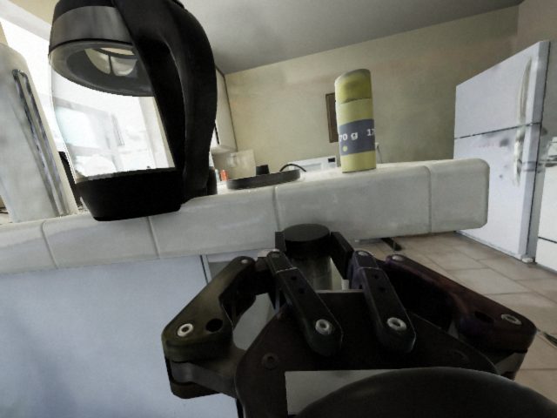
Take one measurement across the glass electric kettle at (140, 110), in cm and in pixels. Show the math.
Actual size ≈ 15.9 cm
Opposite edges: (50, 110), (216, 110)
Size in pixels = 216 - 50 = 166 px
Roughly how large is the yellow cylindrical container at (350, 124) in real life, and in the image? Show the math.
Actual size ≈ 10.6 cm
Opposite edges: (354, 100), (360, 171)
Size in pixels = √((360 - 354)² + (171 - 100)²) = 71 px
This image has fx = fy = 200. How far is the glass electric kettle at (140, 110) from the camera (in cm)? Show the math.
Distance = focal length · actual size / size in pixels = 200 · 15.9 / 166 = 19.2 cm
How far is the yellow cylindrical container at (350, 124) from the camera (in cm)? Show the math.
Distance = focal length · actual size / size in pixels = 200 · 10.6 / 71 = 29.9 cm
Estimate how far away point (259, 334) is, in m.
0.072
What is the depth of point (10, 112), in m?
0.309
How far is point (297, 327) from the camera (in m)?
0.074
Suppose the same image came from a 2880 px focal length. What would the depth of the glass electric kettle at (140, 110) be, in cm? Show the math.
Distance = focal length · actual size / size in pixels = 2880 · 15.9 / 166 = 275.9 cm
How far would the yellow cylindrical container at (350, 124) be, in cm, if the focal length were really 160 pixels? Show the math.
Distance = focal length · actual size / size in pixels = 160 · 10.6 / 71 = 23.9 cm
